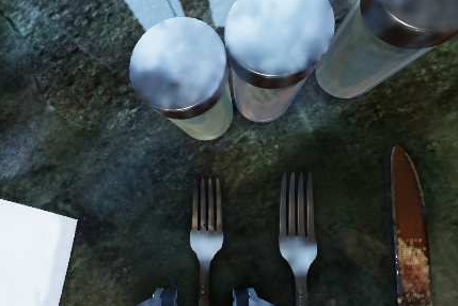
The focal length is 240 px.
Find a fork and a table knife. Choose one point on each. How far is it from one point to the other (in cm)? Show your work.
Fork: at (302, 244), depth ~ 17.0 cm
Table knife: at (409, 234), depth ~ 15.9 cm
Offset in the image plane ~ 6.6 cm
Depth offset = 17.0 - 15.9 = 1.1 cm
Distance = sqrt(offset in the image plane**2 + depth offset**2) = sqrt(6.6**2 + 1.1**2) = 6.7 cm
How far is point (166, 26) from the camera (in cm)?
10.8
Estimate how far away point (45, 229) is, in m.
0.207
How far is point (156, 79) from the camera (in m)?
0.106
